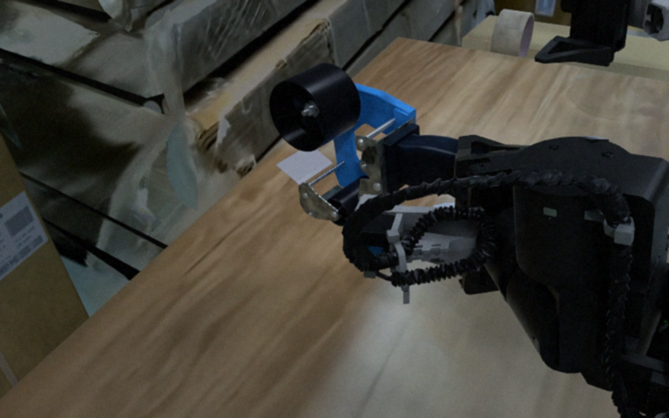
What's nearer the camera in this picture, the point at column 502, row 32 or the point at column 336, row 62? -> The point at column 502, row 32
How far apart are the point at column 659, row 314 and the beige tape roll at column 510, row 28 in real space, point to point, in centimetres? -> About 75.2cm
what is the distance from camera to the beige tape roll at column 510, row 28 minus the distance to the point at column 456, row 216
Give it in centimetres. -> About 61.2cm
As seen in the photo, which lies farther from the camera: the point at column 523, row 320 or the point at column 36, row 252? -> The point at column 36, row 252
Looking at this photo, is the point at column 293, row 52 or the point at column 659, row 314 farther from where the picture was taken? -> The point at column 293, row 52
